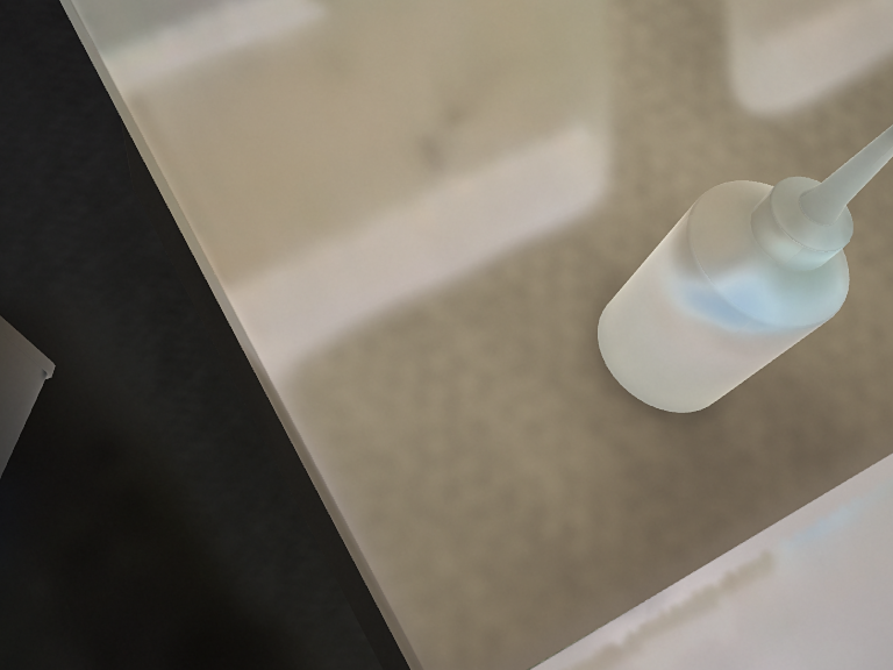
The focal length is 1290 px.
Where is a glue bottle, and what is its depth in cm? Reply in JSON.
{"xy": [729, 293], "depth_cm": 42.7}
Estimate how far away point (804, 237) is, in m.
0.40
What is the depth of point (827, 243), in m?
0.40
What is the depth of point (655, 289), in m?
0.47
